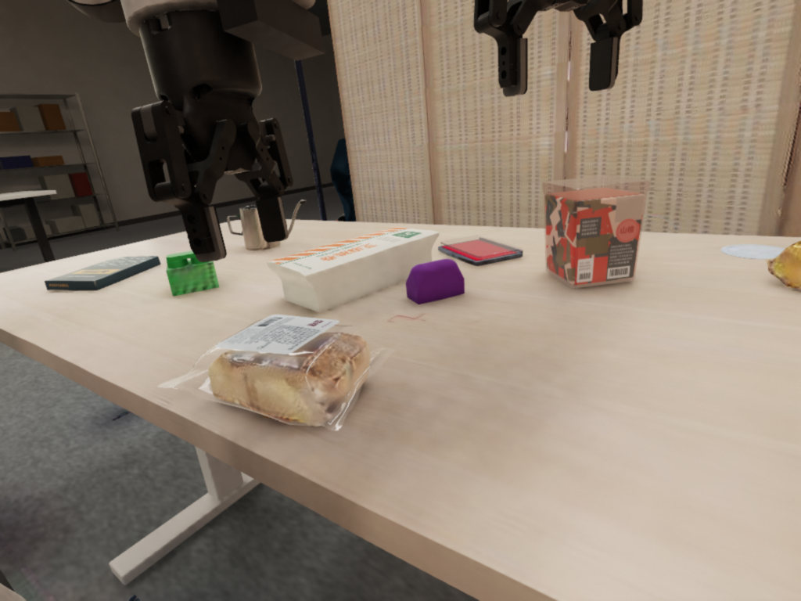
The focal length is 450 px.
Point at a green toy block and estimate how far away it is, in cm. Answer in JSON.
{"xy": [192, 278], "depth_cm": 63.6}
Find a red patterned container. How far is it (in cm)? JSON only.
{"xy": [590, 238], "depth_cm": 50.0}
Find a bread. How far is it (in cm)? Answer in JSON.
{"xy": [304, 353], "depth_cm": 31.2}
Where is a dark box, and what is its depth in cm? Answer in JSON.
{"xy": [97, 274], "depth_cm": 73.5}
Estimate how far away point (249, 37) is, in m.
0.293
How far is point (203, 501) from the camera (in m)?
1.195
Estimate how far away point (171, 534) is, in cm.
109.7
